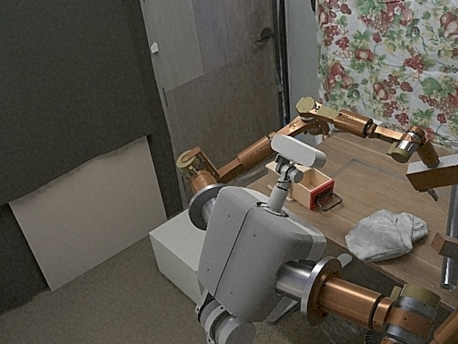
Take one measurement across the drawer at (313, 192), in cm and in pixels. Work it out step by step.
True size ≈ 15.5 cm
Endpoints: (299, 202), (334, 180)
Size in pixels = √((334 − 299)² + (202 − 180)²) = 41 px
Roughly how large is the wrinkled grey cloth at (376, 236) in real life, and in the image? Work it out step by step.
True size ≈ 28.9 cm
Endpoints: (347, 247), (424, 221)
Size in pixels = √((424 − 347)² + (247 − 221)²) = 81 px
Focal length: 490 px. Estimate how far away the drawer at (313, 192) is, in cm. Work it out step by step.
Depth = focal length × true size / size in pixels = 490 × 15.5 / 41 = 185.2 cm
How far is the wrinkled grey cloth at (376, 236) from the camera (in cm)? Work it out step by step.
Depth = focal length × true size / size in pixels = 490 × 28.9 / 81 = 174.8 cm
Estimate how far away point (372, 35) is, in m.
2.085
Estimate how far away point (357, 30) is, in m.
2.130
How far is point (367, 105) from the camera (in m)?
2.290
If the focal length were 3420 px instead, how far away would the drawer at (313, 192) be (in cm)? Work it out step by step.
Depth = focal length × true size / size in pixels = 3420 × 15.5 / 41 = 1292.9 cm
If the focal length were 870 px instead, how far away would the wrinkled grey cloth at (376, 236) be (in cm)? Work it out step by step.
Depth = focal length × true size / size in pixels = 870 × 28.9 / 81 = 310.4 cm
